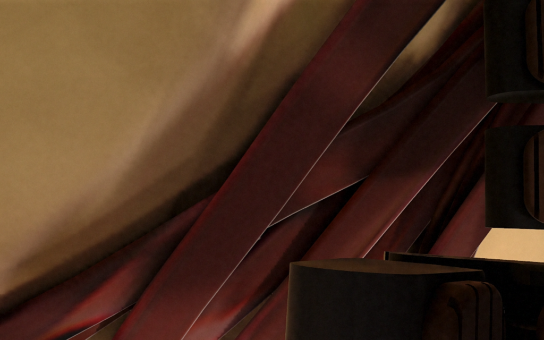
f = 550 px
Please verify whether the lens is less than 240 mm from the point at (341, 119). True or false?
True
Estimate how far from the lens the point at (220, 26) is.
Roughly 11.5 cm.
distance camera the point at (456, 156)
That's 15.6 cm.
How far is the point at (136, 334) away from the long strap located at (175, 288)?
Looks like 1.5 cm.
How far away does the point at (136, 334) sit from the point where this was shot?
That's 12.8 cm.
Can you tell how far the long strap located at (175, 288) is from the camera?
I'd say 12.6 cm.
